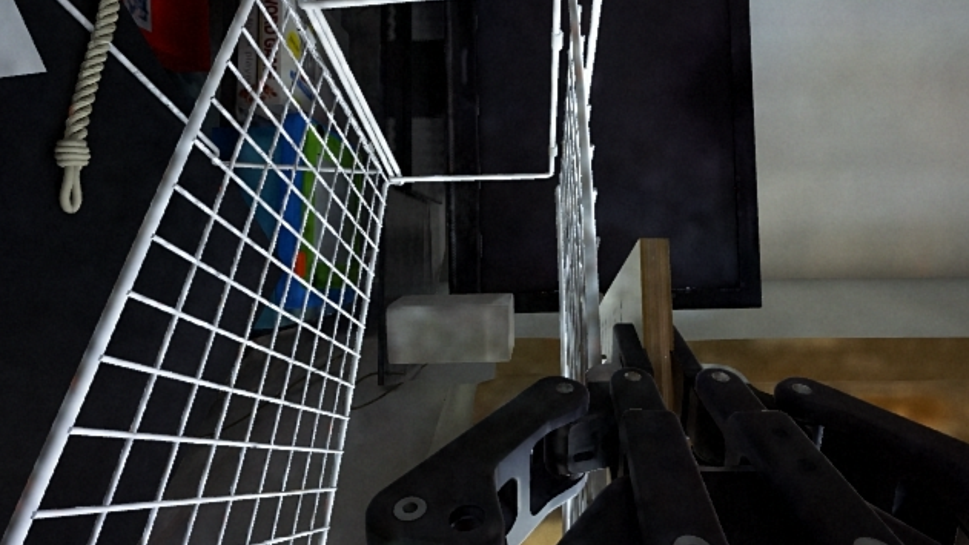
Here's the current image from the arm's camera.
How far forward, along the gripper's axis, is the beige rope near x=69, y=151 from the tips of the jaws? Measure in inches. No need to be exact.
approx. 8 inches
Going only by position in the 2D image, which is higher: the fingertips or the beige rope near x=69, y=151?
the beige rope near x=69, y=151
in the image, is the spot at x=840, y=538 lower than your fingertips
yes
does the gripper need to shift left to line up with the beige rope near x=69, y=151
yes
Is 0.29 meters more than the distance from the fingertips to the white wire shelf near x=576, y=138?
yes
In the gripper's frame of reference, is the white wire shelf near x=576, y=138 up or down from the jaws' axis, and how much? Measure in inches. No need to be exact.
3 inches up
